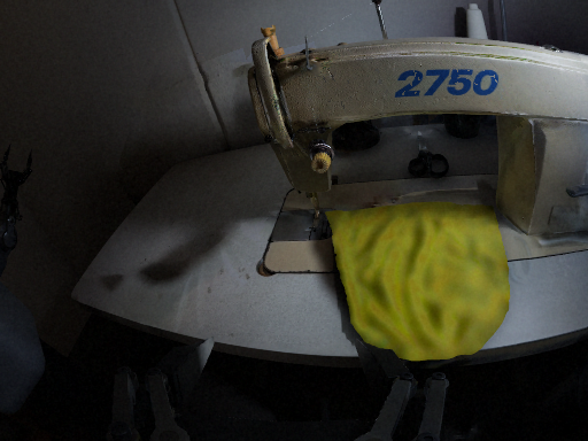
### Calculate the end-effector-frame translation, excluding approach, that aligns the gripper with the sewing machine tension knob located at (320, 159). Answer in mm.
right 31 mm, then up 133 mm

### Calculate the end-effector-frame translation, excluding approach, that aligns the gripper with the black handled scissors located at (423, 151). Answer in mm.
right 241 mm, then up 206 mm

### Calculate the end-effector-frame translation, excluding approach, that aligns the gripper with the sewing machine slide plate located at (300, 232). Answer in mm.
right 15 mm, then up 62 mm

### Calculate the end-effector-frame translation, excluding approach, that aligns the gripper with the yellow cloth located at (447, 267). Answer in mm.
right 176 mm, then up 26 mm

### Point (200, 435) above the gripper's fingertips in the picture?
no

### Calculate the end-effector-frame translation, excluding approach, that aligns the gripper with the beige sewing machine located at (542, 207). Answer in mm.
right 306 mm, then up 93 mm

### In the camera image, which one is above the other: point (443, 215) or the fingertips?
point (443, 215)

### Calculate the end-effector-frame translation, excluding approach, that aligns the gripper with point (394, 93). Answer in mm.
right 94 mm, then up 187 mm

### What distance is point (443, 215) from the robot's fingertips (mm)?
approx. 275 mm

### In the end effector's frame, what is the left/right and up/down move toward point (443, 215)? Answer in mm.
right 206 mm, then up 85 mm

